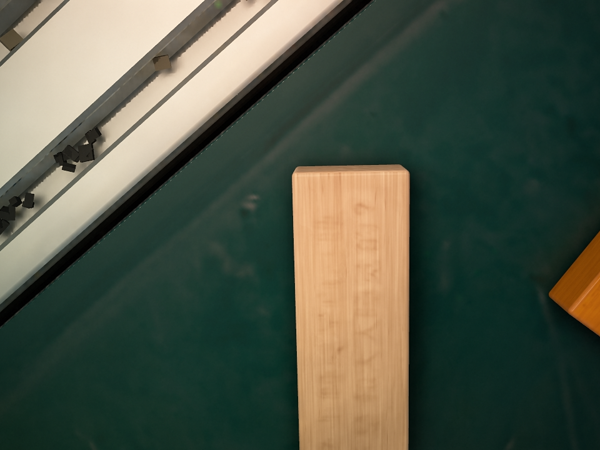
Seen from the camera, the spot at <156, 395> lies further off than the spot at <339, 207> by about 25mm.
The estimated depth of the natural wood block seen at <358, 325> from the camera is 141mm.
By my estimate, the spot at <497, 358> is 156mm from the camera.
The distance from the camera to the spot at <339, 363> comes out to 142mm.
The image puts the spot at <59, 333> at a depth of 160mm.
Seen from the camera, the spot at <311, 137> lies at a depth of 149mm.
